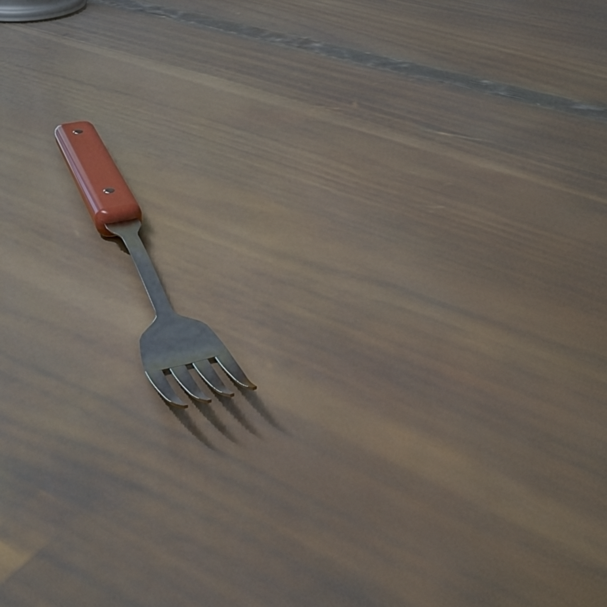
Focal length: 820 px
Question: the fork at pixel (102, 178) further than 5.3 in from cam
Answer yes or no.
Answer: yes

Question: Ranking point (299, 436) and point (50, 287) by distance from the camera, which comes out farther?
Answer: point (50, 287)

Question: What is the distance between the camera and point (309, 519)?
Answer: 7.6 in

Question: point (220, 490) vs point (308, 273), which is further away
Answer: point (308, 273)

Question: Point (280, 448) is how far from the camera?
Answer: 8.4 in

Question: What is the Euclidean distance between point (299, 436) and the fork at pixel (102, 178)?
Answer: 5.7 in

